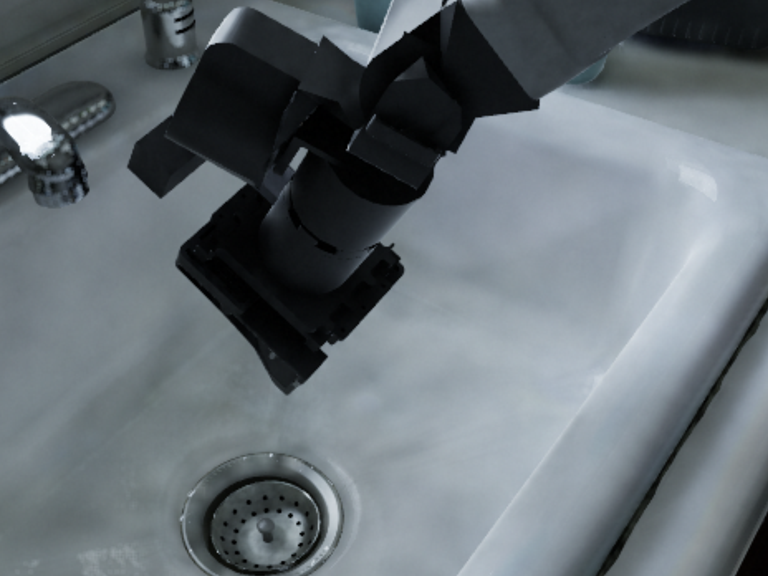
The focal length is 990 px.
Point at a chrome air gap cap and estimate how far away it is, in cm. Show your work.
Pixel: (174, 33)
Edge pixels: (144, 30), (195, 25)
Span in the image = sqrt((195 - 144)^2 + (30 - 25)^2) = 51 px
Real span ≈ 4.0 cm
Distance = focal length * real span / span in the image = 990 * 4.0 / 51 = 77.6 cm
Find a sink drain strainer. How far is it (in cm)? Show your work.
Pixel: (280, 518)
Edge pixels: (210, 528), (321, 528)
Span in the image = 321 - 210 = 111 px
Real span ≈ 8.0 cm
Distance = focal length * real span / span in the image = 990 * 8.0 / 111 = 71.4 cm
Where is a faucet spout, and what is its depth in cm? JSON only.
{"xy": [37, 144], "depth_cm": 42.7}
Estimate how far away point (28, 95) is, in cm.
75.6
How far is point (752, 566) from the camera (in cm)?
146.0
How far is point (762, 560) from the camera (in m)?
1.468
